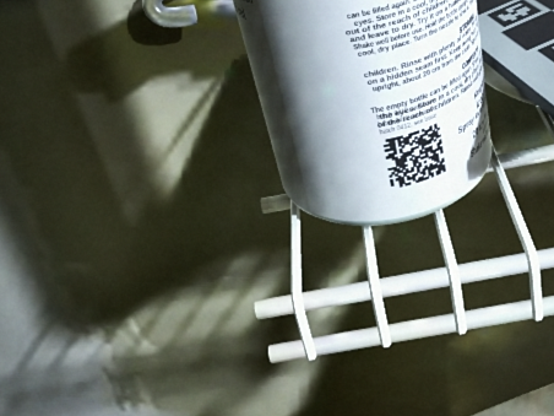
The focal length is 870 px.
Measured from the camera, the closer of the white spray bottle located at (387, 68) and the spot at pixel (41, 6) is the white spray bottle located at (387, 68).
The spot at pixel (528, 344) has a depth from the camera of 0.72 meters.
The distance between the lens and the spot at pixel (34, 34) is 0.58 meters.
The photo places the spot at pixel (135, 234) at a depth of 0.66 meters.
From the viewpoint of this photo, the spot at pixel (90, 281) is 0.69 meters away.
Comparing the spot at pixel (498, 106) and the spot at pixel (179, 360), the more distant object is the spot at pixel (179, 360).
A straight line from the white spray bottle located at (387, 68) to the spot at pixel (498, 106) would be 0.36 meters long.
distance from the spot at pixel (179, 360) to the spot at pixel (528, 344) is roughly 0.29 meters
